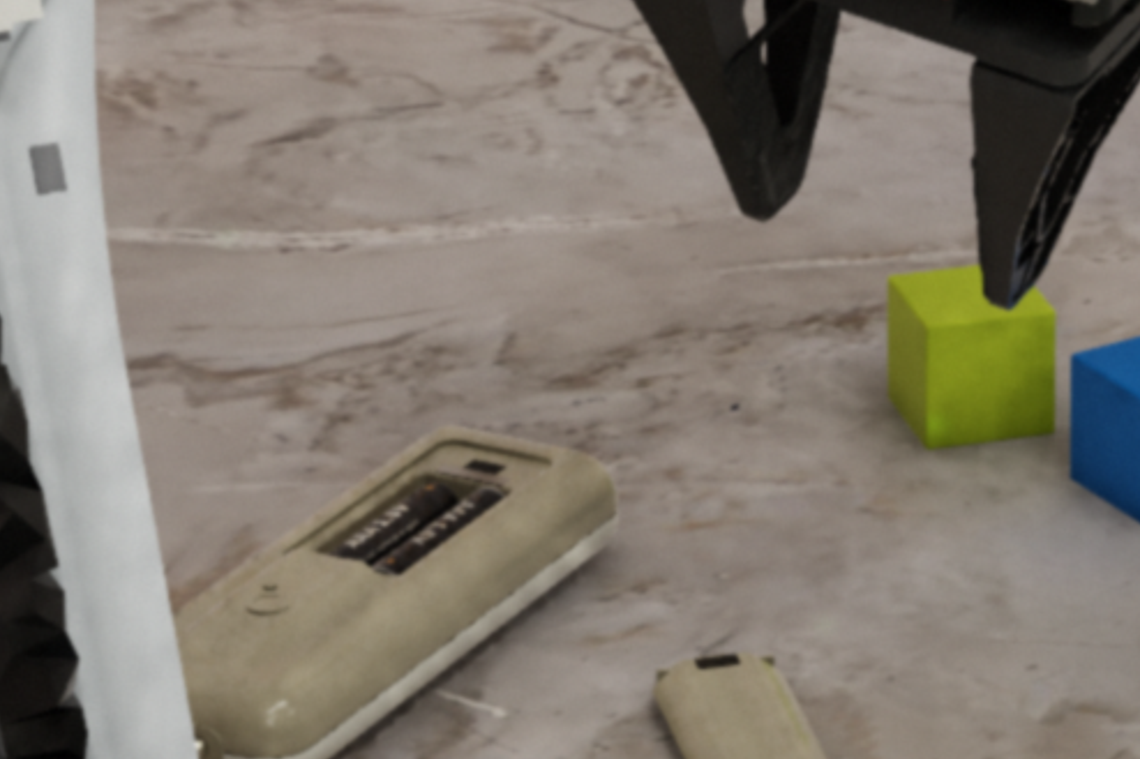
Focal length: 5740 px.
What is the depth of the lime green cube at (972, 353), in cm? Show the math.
Physical size ≈ 4.1 cm
Endpoints: (970, 265), (974, 442)
Size in pixels = √((974 - 970)² + (442 - 265)²) = 177 px
Depth = focal length · physical size / size in pixels = 5740 · 4.1 / 177 = 133.0 cm
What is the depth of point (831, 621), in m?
1.17
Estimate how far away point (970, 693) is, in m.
1.14
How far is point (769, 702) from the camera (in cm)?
111.4
